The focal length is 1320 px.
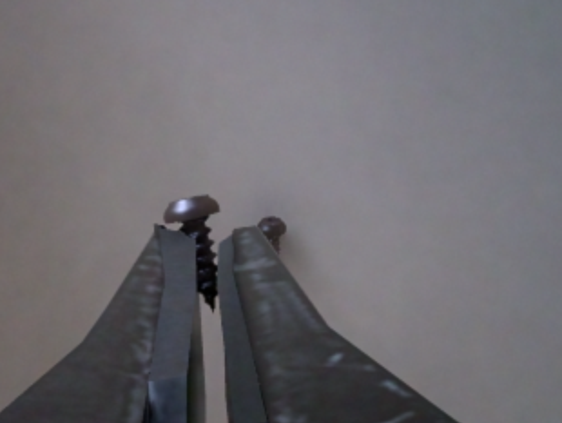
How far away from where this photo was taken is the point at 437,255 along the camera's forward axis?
0.287 metres

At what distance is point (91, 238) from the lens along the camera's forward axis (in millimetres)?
283

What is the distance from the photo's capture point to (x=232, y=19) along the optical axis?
0.893 feet

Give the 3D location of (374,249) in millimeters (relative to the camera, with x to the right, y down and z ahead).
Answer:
(20, 8, 286)

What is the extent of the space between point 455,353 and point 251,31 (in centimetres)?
8.4

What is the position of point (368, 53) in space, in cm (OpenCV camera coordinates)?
(1.8, -3.2, 27.5)

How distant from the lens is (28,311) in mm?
287

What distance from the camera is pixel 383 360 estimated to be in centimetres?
29.3

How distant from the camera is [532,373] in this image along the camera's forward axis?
0.295m

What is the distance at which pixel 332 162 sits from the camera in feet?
0.921

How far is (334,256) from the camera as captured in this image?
0.286 m

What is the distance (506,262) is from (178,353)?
7.66 inches

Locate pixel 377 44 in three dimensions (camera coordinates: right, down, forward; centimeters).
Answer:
(2.0, -3.4, 27.5)

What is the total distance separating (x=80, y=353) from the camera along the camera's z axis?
0.106 meters
